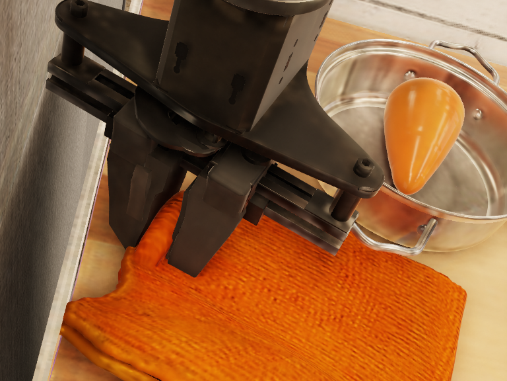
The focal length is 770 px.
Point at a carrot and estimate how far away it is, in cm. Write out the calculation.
Location: (414, 124)
Endpoints: (390, 167), (445, 83)
Apparent size = sqrt((445 - 390)^2 + (167 - 83)^2) = 100 px
True size ≈ 4.2 cm
Distance from the camera = focal length * true size / apparent size = 770 * 4.2 / 100 = 32.3 cm
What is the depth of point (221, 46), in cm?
18.3
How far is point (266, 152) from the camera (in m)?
0.199
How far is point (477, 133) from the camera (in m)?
0.339
